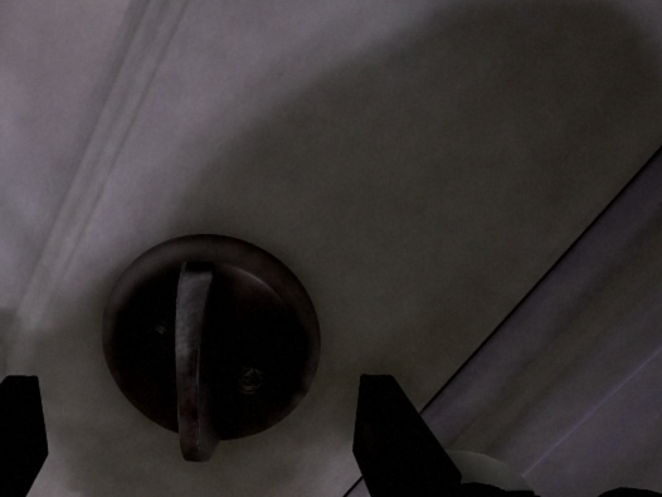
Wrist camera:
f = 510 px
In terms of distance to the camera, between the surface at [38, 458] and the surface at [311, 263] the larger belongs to the surface at [311, 263].
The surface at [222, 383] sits 13.2 centimetres from the camera.
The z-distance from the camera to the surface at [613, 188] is 13.8 centimetres.
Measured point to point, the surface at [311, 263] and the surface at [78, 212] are 6.7 centimetres apart.
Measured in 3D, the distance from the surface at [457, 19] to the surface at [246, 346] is 8.9 centimetres.
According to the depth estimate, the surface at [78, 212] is 13.3 centimetres from the camera.
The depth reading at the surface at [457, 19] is 12.6 centimetres.
